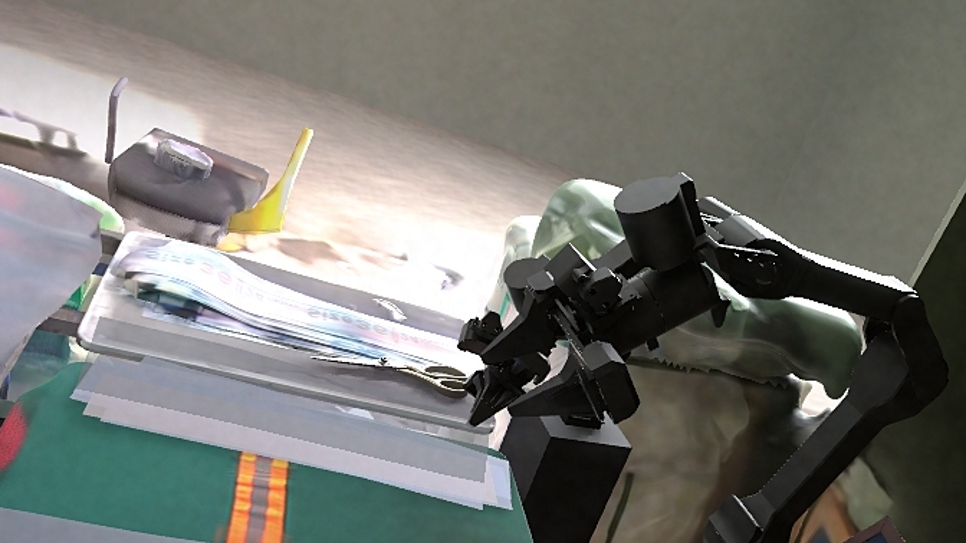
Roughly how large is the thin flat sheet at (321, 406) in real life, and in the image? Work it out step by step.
Real span ~ 48.1 cm
Opposite edges: (87, 351), (488, 445)
Span in the image = sqrt((488 - 87)**2 + (445 - 351)**2) = 412 px
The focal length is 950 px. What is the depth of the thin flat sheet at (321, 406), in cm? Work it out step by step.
Depth = focal length * real span / span in the image = 950 * 48.1 / 412 = 110.9 cm
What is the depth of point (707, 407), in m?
2.148
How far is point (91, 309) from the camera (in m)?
1.244
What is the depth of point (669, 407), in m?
2.114
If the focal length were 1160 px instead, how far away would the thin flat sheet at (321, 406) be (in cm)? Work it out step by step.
Depth = focal length * real span / span in the image = 1160 * 48.1 / 412 = 135.4 cm
